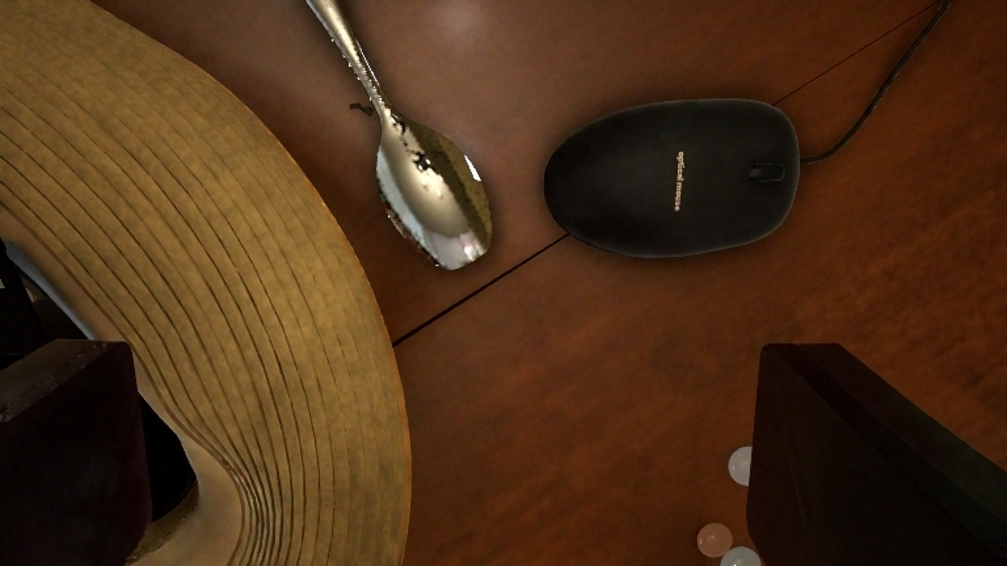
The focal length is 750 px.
- Let me check the distance from the black cable @ (927, 29) to the black computer mouse @ (677, 188). A rough figure will do.
- 5 in
- Does a 3.7 in opening suffice to grasp the black computer mouse @ (677, 188) across its width?
- yes
- longest dimension the black computer mouse @ (677, 188)
A rough figure will do.
- 4 in
